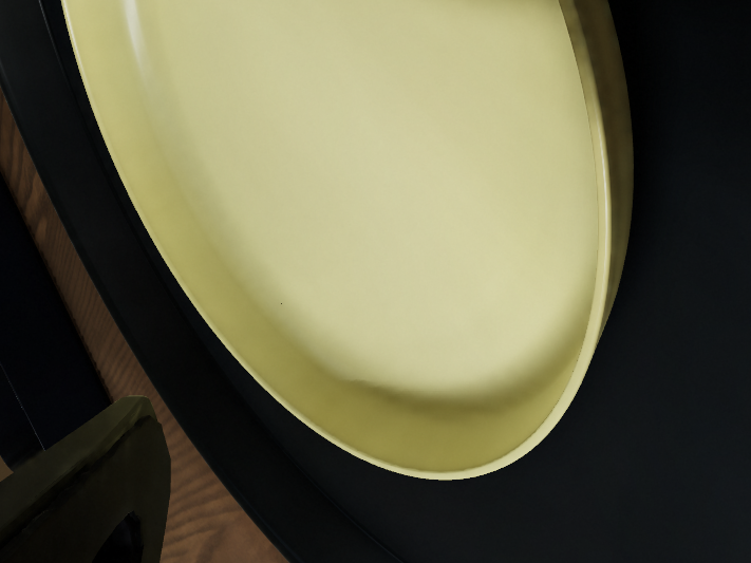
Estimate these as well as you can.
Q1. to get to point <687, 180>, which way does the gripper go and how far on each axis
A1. Right: 1.5 inches, up: 0.4 inches, forward: 2.0 inches

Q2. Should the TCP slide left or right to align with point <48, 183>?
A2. Left

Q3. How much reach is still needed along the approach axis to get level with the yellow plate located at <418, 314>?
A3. 3.6 inches

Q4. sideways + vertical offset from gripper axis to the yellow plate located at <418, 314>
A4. Left: 0.2 inches, down: 1.9 inches

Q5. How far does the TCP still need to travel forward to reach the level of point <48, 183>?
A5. 8.4 inches

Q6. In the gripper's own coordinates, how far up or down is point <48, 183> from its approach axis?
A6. Down: 3.1 inches

